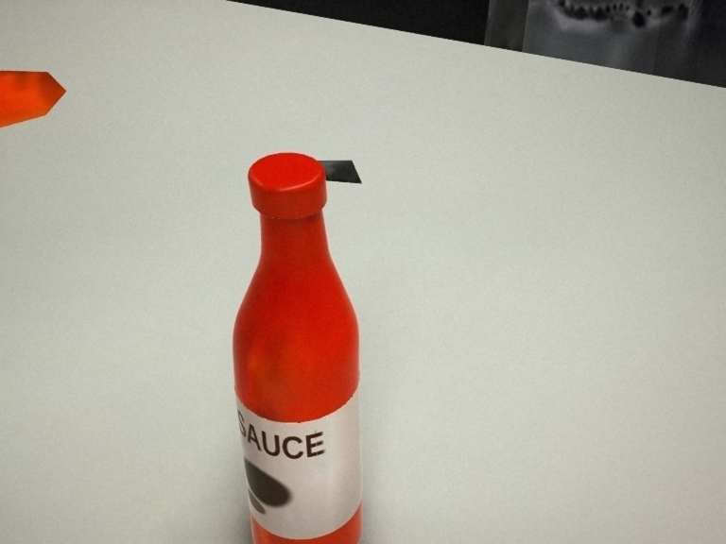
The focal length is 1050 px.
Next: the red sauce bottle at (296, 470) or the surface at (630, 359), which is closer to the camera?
The red sauce bottle at (296, 470).
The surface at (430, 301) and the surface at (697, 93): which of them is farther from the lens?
The surface at (697, 93).
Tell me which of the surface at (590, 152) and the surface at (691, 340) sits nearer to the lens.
The surface at (691, 340).
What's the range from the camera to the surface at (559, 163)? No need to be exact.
46 centimetres.
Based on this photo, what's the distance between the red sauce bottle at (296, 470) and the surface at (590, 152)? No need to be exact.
27 centimetres.
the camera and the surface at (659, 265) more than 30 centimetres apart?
Yes.
